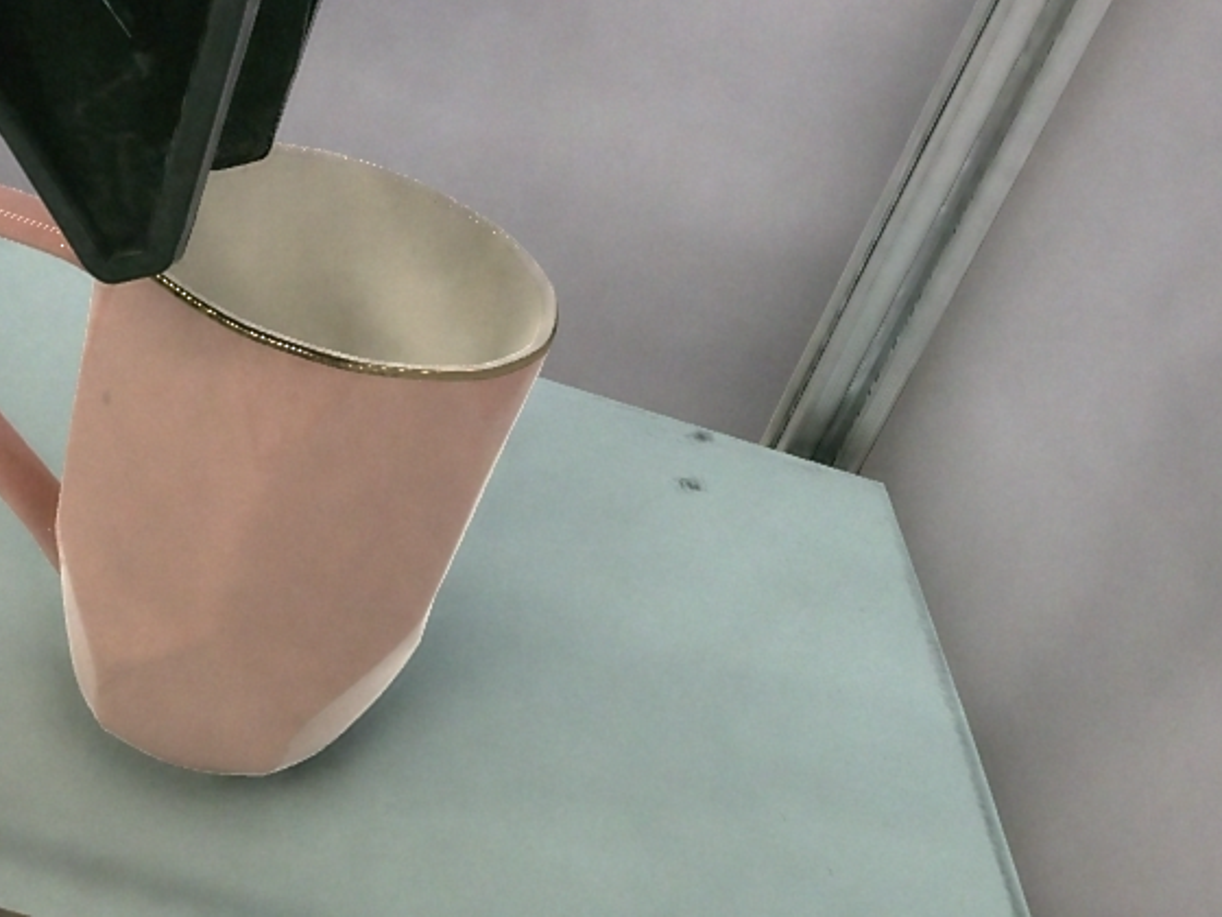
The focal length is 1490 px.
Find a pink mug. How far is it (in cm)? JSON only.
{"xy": [313, 527], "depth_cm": 25.8}
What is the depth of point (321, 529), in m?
0.259
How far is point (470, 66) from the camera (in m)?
0.495
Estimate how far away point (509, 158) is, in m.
0.511
